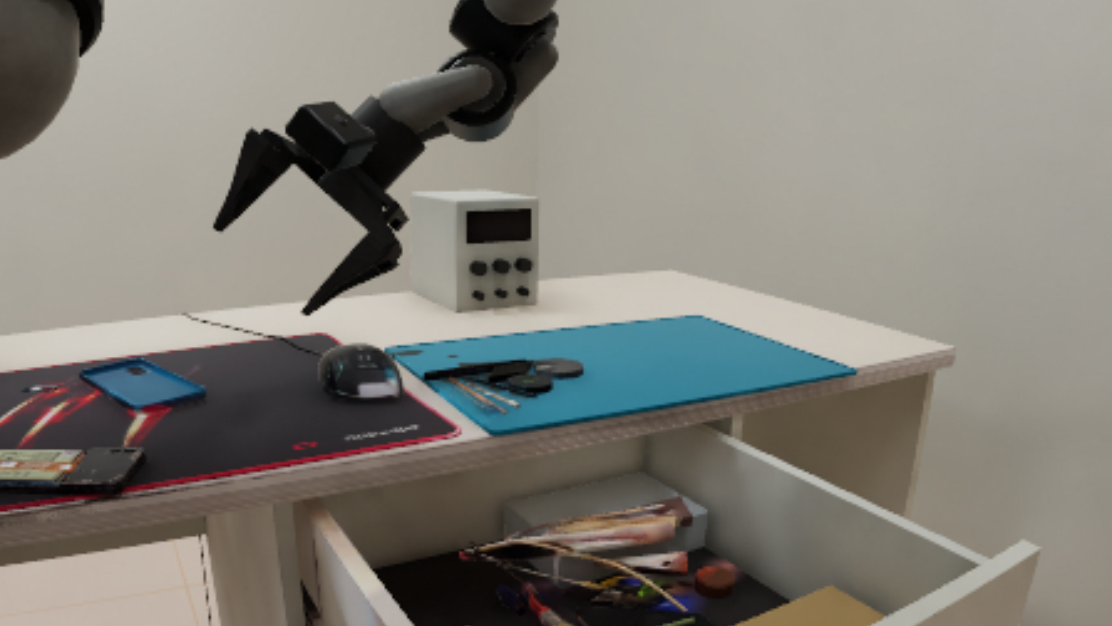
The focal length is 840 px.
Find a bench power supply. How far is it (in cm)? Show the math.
Pixel: (467, 237)
Opposite edges: (474, 191), (474, 310)
Span in pixels = 310 − 191 = 119 px
Real span ≈ 16.6 cm
Distance from the camera = focal length × real span / span in pixels = 840 × 16.6 / 119 = 117.2 cm
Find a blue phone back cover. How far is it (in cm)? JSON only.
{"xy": [112, 383], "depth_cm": 79.7}
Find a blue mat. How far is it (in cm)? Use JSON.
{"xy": [624, 368], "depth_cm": 87.4}
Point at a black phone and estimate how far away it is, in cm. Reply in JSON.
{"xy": [11, 478], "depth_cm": 54.6}
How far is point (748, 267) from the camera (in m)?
1.959
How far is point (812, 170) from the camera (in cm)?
173.0
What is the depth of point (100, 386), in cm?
76.4
